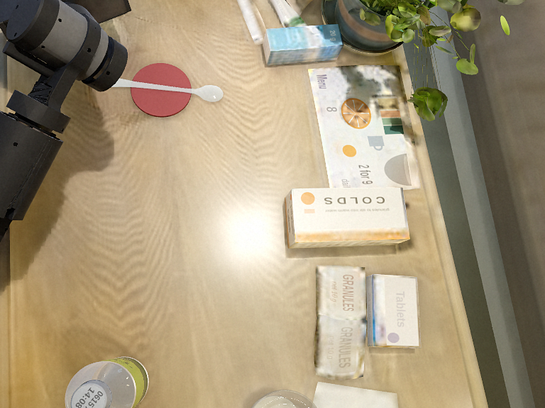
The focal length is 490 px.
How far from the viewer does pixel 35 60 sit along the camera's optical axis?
18.89 inches

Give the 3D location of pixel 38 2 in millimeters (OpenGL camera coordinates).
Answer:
(-213, 184, -450)

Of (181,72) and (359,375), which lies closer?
(359,375)

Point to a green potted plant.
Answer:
[394,21]

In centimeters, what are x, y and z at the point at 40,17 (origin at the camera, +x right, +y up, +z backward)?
(-21.0, 17.0, -44.7)

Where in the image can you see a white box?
(378, 222)

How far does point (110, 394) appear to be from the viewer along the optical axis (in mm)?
430

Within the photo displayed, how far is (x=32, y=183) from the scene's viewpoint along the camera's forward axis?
49.3 centimetres

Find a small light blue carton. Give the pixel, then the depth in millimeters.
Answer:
(291,49), 739 millimeters

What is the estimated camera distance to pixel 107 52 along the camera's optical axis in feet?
1.67

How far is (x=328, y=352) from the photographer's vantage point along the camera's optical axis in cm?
66.1

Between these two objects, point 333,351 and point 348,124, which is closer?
point 333,351

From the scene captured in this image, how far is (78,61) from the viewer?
48.4 cm

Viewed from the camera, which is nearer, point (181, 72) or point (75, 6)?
point (75, 6)

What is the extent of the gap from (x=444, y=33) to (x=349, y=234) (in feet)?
0.97

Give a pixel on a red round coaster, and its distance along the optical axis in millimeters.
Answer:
(161, 103), 723 millimeters

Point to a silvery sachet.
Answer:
(338, 292)

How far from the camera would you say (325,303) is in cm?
67.8

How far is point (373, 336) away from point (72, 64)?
1.606 ft

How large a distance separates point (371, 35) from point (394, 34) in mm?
142

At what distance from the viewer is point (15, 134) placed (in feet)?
1.54

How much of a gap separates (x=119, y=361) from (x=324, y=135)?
1.415 feet
